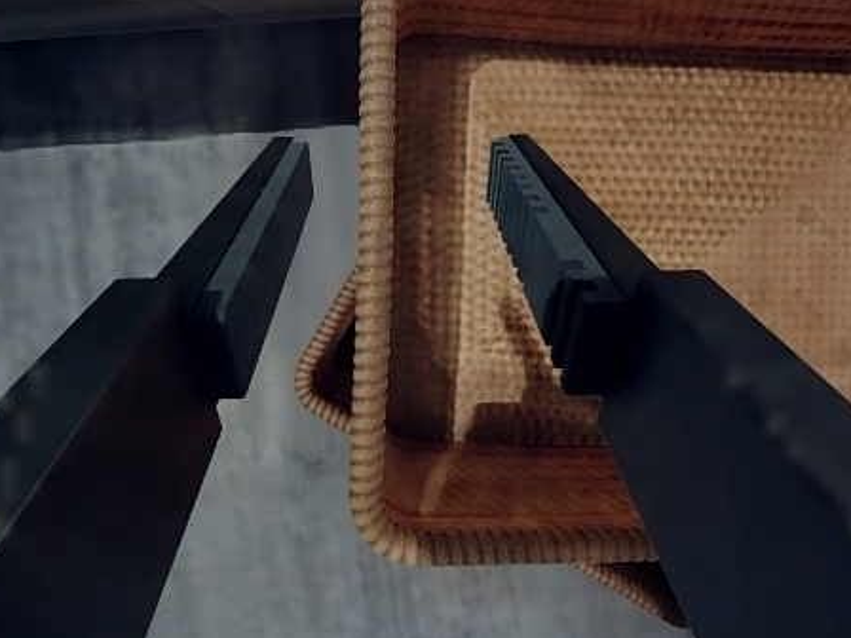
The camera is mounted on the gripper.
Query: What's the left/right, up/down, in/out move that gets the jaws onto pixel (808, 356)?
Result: right by 27.3 cm; down by 18.6 cm; forward by 15.1 cm
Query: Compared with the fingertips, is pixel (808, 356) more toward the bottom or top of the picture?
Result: bottom
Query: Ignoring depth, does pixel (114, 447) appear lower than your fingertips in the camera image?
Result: yes
